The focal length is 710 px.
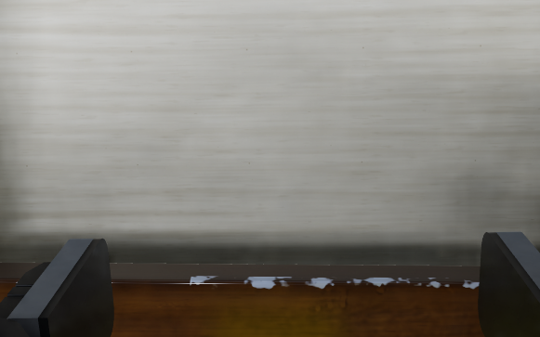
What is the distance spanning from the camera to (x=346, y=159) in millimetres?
304

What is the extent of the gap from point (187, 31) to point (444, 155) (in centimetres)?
12.0

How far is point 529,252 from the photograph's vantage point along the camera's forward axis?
132 mm

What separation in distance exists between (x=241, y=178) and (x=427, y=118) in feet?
0.271

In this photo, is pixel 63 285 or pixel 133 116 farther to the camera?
pixel 133 116

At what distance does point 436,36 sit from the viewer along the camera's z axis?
0.961ft

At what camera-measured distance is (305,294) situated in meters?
0.226

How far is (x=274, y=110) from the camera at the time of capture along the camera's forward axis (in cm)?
30.0

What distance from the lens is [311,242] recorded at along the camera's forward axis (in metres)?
0.312

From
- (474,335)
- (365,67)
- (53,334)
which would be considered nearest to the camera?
(53,334)

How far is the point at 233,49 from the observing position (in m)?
0.295

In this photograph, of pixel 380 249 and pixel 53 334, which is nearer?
pixel 53 334

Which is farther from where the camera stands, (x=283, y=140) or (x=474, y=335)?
(x=283, y=140)

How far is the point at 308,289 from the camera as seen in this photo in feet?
0.740

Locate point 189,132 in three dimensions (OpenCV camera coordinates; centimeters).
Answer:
(-3.4, -1.5, 30.2)

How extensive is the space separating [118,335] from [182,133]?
0.330ft

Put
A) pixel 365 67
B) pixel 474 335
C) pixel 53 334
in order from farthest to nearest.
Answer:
pixel 365 67
pixel 474 335
pixel 53 334

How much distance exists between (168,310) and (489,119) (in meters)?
0.158

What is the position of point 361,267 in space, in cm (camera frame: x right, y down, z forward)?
(3.0, 3.3, 23.6)

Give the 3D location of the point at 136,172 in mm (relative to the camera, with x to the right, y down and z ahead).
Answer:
(-58, 2, 306)

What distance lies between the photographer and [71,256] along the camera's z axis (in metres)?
0.136

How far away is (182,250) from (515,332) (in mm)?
204
